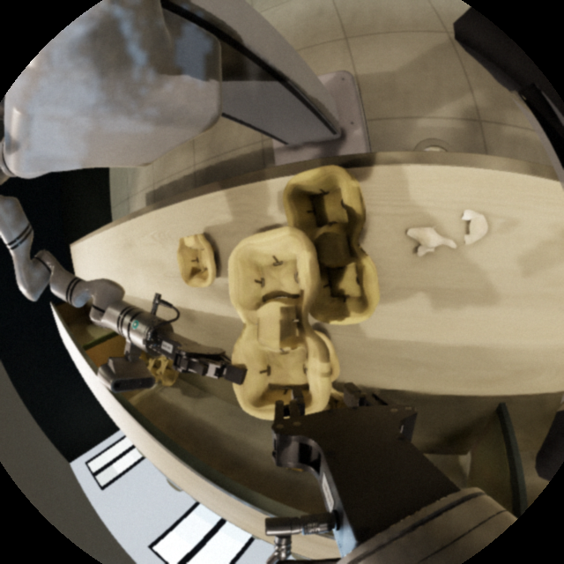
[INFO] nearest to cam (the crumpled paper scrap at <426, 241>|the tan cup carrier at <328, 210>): the crumpled paper scrap
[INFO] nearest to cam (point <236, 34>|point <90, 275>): point <236, 34>
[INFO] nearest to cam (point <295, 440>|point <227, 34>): point <295, 440>
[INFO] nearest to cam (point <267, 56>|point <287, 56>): point <267, 56>
